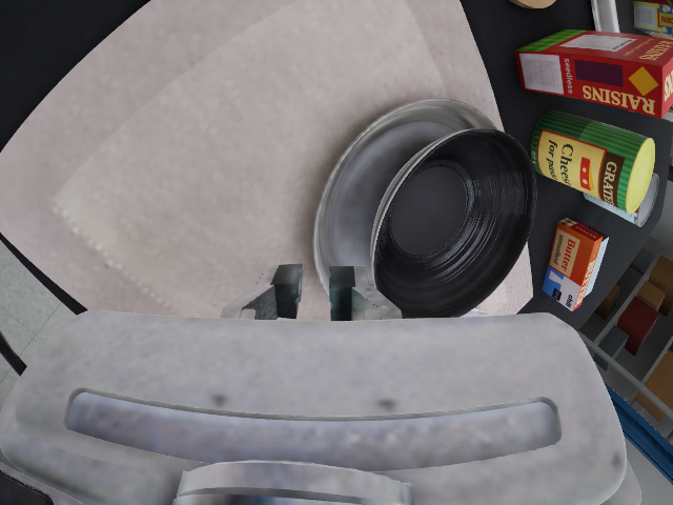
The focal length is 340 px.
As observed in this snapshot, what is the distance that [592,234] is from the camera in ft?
0.99

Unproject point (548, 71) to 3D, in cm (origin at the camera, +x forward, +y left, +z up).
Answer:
(19.3, -15.3, 13.1)

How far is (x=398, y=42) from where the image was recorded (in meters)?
0.18

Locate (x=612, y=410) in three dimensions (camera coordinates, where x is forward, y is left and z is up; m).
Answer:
(0.072, -0.083, -0.047)

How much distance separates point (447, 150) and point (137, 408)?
8.55 inches

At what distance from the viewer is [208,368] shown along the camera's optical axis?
93 mm

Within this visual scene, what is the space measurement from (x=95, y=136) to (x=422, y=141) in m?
0.19

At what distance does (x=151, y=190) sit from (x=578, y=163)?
29.8 centimetres

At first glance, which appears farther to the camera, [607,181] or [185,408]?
[607,181]

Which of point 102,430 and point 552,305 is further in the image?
point 552,305

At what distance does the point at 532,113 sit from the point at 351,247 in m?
0.20

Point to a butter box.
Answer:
(584, 243)

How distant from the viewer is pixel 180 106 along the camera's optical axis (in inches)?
5.87

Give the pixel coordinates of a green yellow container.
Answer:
(626, 182)

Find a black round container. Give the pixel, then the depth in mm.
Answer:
[435, 245], 259 mm

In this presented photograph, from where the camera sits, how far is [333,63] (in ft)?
0.56

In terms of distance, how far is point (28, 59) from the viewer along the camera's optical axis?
10.2cm

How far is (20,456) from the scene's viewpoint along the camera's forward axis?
49 millimetres

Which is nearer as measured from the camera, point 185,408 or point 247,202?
point 185,408

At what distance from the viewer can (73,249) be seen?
15.5 centimetres
